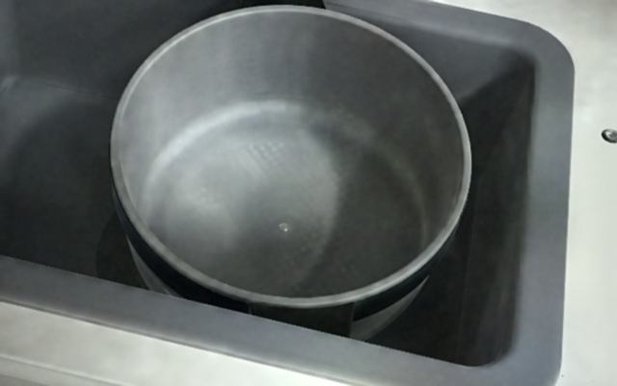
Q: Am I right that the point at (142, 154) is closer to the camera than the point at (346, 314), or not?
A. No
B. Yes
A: A
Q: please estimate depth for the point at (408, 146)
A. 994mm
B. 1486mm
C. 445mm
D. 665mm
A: C
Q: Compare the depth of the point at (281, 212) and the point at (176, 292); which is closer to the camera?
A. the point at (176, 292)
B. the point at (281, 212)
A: A
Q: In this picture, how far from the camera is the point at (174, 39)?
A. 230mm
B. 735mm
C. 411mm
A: C
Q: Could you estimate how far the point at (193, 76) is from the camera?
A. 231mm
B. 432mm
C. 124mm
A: B
